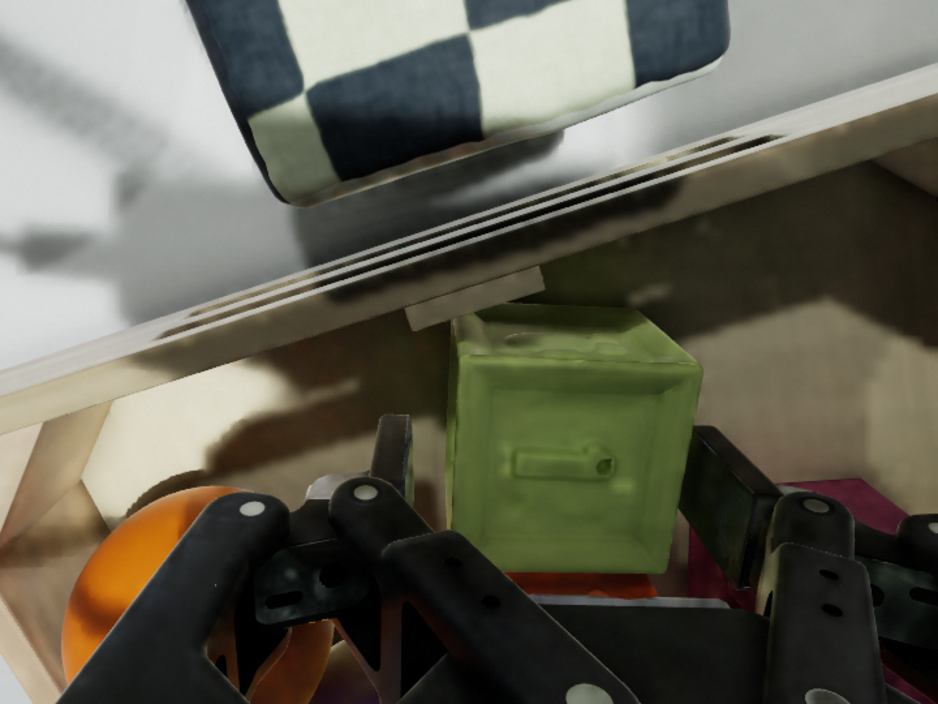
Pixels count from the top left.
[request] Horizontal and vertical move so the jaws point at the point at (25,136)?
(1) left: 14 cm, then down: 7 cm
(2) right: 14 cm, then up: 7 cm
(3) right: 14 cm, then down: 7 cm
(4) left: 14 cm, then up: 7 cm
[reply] 4
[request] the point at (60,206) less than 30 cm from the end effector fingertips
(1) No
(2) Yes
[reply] 2
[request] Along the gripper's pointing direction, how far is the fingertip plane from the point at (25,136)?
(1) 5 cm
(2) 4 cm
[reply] 2
